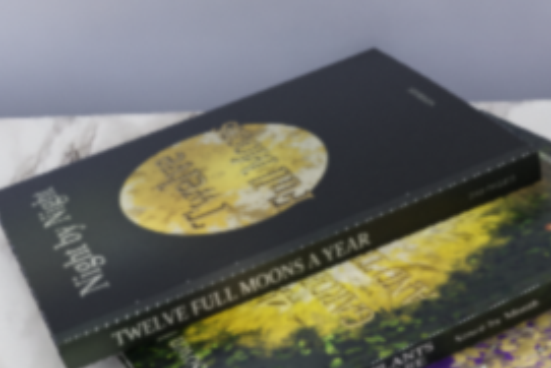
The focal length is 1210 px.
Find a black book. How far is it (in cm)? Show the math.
Pixel: (167, 222)
Edge pixels: (26, 284), (473, 105)
Size in the image = sqrt((473 - 26)^2 + (284 - 105)^2) = 482 px
Physical size ≈ 21.6 cm
Depth = focal length * physical size / size in the image = 1210 * 21.6 / 482 = 54.2 cm
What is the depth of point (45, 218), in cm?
56.0
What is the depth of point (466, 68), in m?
0.66
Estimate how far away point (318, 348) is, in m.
0.45
